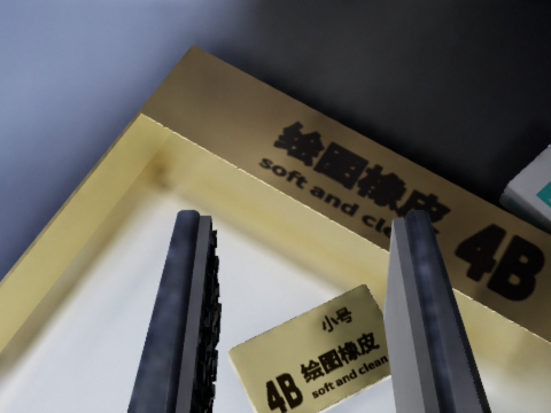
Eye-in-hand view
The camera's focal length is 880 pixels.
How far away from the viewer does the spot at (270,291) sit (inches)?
8.8 in

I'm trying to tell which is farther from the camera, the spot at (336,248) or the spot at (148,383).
The spot at (336,248)

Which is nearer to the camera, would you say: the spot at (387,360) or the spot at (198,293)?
The spot at (198,293)

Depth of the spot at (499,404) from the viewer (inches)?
8.3 in

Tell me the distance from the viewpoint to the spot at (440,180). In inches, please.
8.3 in

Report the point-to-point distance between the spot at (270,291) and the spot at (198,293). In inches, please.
3.4 in

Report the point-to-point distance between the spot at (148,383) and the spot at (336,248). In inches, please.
4.4 in

